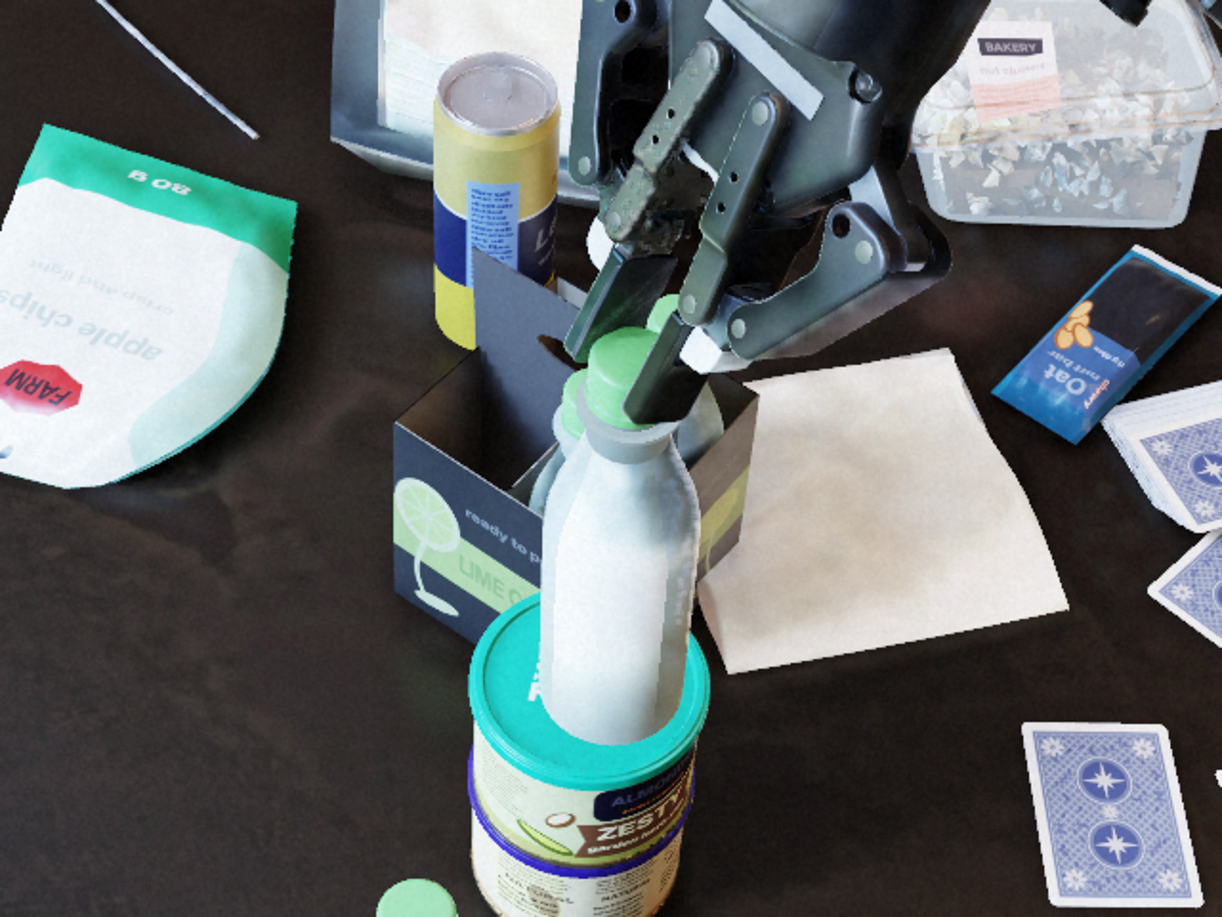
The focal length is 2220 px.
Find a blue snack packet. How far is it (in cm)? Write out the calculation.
Location: (1058, 386)
Edges: (1073, 307), (1143, 378)
Size in pixels = sqrt((1143 - 1073)**2 + (378 - 307)**2) = 100 px
Physical size ~ 5.0 cm
Distance = focal length * physical size / size in pixels = 2220 * 5.0 / 100 = 111.0 cm
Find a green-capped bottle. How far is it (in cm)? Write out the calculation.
Location: (598, 514)
Edges: (542, 533), (698, 538)
Size in pixels = sqrt((698 - 542)**2 + (538 - 533)**2) = 156 px
Physical size ~ 4.8 cm
Distance = focal length * physical size / size in pixels = 2220 * 4.8 / 156 = 68.3 cm
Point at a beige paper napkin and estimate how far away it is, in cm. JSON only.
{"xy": [883, 497], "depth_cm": 102.1}
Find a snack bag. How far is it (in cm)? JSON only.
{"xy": [157, 337], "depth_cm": 104.0}
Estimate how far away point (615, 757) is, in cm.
78.5
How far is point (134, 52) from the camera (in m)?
1.212
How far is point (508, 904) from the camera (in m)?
0.868
